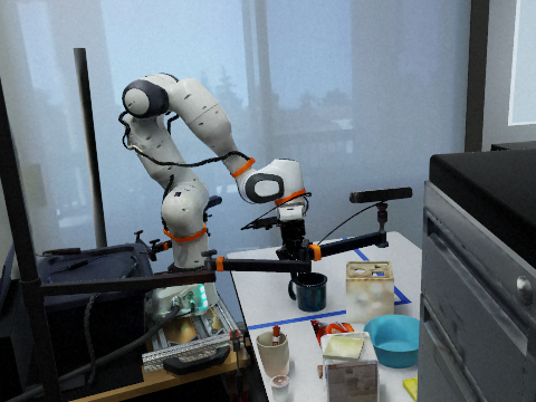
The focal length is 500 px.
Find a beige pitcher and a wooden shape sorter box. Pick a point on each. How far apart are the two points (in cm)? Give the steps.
Beige pitcher: at (273, 366), depth ≈ 121.5 cm
Wooden shape sorter box: at (381, 302), depth ≈ 145.9 cm
Offset across the image ≈ 31.1 cm
Depth offset = 145.9 - 121.5 = 24.4 cm
Distance = sqrt(offset across the image^2 + depth offset^2) = sqrt(31.1^2 + 24.4^2) = 39.5 cm
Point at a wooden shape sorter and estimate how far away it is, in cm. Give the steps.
Pixel: (366, 267)
Edges: (349, 270), (388, 270)
Size in pixels = 388 - 349 = 39 px
True size ≈ 11.6 cm
Distance = focal length * true size / size in pixels = 500 * 11.6 / 39 = 148.7 cm
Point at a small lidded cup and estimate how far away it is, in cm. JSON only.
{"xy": [279, 389], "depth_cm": 113.8}
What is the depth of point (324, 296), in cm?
155.9
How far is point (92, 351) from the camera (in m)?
1.27
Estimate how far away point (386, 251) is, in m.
2.02
